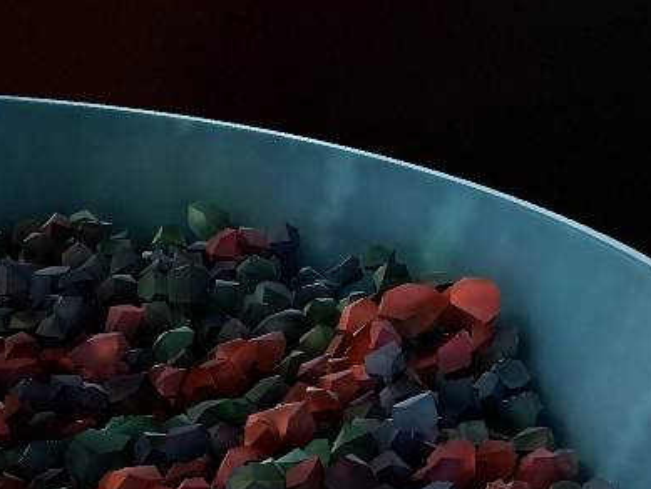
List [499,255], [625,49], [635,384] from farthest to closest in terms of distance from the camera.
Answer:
1. [625,49]
2. [499,255]
3. [635,384]

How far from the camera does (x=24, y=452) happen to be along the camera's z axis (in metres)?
0.16

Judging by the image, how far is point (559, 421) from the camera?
159mm

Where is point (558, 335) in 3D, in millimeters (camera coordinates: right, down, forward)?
(30, 12, 164)

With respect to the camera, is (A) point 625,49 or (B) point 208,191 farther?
(A) point 625,49

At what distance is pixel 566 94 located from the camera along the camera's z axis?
767 mm

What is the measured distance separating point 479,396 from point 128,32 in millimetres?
658

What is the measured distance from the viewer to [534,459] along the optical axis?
0.15 metres

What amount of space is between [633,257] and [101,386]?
0.07 m

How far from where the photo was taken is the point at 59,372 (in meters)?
0.17

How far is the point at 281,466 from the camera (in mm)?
147

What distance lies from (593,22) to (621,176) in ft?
0.32

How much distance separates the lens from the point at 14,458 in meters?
0.16

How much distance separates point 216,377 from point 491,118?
62.4cm

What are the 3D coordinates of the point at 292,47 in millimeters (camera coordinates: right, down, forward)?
(-20, -121, 777)

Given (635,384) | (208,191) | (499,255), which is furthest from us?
(208,191)

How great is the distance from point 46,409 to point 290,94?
62.7cm

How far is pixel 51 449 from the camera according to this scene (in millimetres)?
157

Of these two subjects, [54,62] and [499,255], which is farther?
[54,62]

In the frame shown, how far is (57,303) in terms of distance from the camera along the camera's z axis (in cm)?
17.5

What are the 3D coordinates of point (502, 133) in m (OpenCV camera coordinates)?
(0.110, -0.069, 0.775)

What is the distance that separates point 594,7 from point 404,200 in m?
0.61
